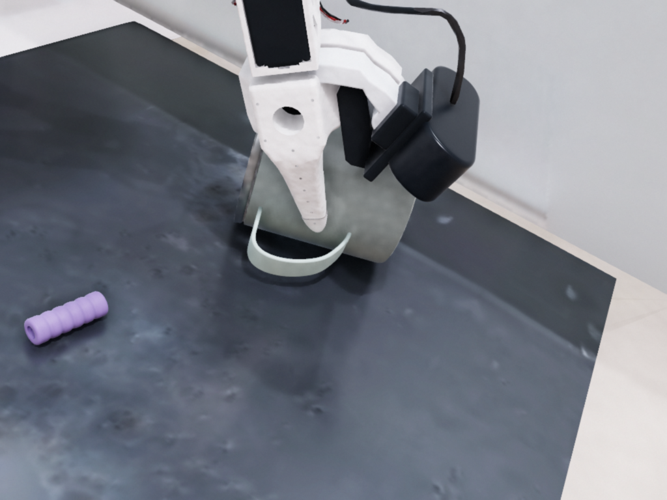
range to the purple pen grip near (x=58, y=325)	0.311 metres
point (x=382, y=446) observed depth	0.327 metres
front-most of point (x=367, y=457), point (x=619, y=226)	point (x=367, y=457)
